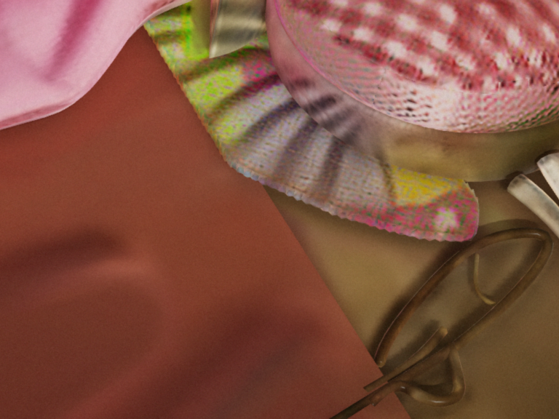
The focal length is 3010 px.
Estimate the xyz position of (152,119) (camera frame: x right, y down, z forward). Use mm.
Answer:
(-25, -18, 603)

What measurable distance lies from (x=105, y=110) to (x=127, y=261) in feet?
0.136

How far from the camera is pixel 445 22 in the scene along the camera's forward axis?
0.595 m

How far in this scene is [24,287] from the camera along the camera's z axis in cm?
56.6

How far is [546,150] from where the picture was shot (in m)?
0.605

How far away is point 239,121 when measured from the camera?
60.5cm

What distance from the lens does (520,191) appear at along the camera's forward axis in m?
0.603

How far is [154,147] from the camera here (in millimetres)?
598

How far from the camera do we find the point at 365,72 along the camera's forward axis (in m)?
0.593

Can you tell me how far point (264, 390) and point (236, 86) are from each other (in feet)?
0.264

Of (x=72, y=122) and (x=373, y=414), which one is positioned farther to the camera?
(x=72, y=122)

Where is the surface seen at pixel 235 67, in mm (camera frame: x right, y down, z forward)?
(-9, -29, 616)

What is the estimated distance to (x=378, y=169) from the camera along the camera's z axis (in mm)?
603

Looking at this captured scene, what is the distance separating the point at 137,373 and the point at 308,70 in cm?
8.1

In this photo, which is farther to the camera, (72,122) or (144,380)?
(72,122)

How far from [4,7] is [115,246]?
5.3cm

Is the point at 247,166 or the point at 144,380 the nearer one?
the point at 144,380

